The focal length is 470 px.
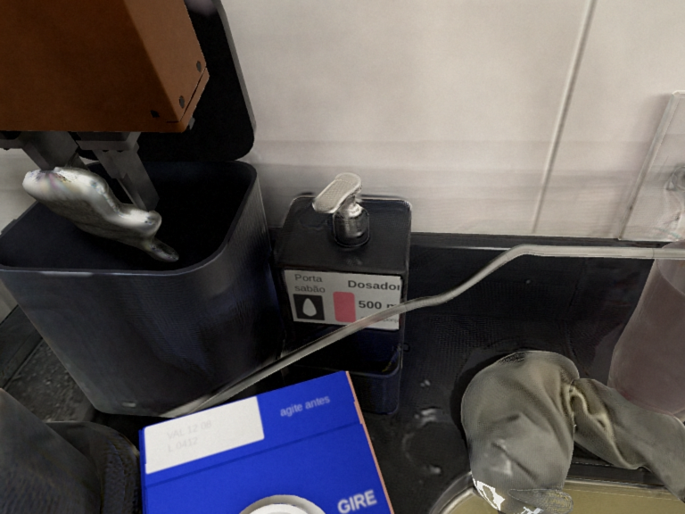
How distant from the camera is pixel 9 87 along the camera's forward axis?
20.4 centimetres

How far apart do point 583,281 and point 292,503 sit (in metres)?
0.344

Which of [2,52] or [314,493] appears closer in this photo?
[314,493]

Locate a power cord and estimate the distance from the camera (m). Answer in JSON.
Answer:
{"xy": [398, 308], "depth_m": 0.291}

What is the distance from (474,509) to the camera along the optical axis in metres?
0.360

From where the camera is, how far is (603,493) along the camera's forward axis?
344mm

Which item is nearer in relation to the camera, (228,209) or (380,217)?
(380,217)

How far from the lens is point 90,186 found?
0.260 m

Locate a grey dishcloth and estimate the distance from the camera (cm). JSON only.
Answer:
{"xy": [511, 426], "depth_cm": 32.6}

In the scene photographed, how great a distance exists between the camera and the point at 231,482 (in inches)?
5.90

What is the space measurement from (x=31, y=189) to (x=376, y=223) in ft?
0.713

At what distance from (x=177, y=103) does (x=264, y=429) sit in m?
0.142

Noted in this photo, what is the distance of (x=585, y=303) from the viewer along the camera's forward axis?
418mm

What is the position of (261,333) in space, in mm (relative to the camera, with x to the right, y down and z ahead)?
(-63, 60, 369)

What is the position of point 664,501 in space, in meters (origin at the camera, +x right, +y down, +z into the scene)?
(0.233, 0.177, 0.340)

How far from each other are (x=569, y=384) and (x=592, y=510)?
0.104 m

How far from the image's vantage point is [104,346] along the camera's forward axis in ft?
1.052

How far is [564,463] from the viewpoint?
317 millimetres

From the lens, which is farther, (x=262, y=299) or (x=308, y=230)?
(x=262, y=299)
